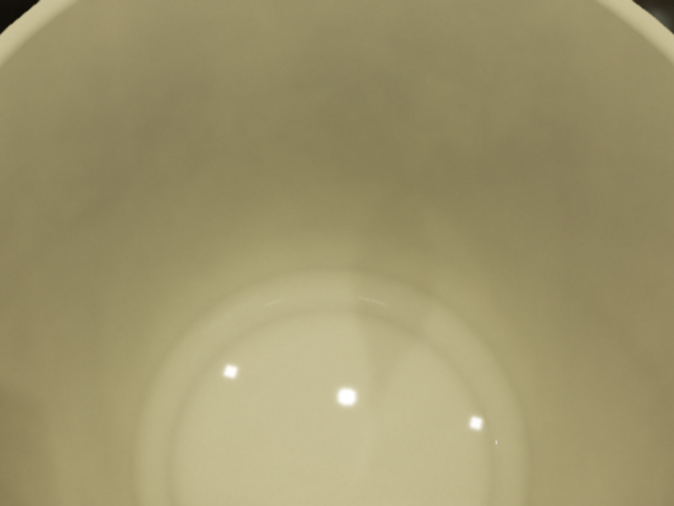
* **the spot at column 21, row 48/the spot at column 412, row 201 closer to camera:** The spot at column 21, row 48.
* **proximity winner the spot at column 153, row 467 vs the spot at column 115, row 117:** The spot at column 115, row 117.
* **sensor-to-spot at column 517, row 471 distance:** 16.7 centimetres.
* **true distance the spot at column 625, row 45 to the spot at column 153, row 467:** 10.8 centimetres.
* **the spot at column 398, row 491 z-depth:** 17.1 centimetres.
